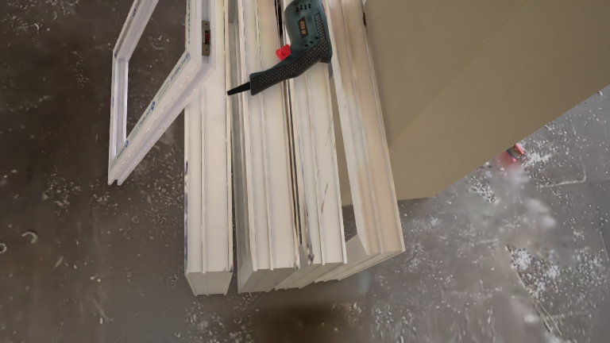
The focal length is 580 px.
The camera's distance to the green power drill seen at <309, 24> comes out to 1.150 m.
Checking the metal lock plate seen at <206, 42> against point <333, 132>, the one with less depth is the metal lock plate seen at <206, 42>.
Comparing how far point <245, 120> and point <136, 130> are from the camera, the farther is point <136, 130>.
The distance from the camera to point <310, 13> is 1.157 m.
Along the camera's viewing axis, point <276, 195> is 1.115 m out.
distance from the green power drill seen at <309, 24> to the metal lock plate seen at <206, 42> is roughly 0.251 m
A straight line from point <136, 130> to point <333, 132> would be 0.488 m long.
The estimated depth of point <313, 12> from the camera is 1.159 m.
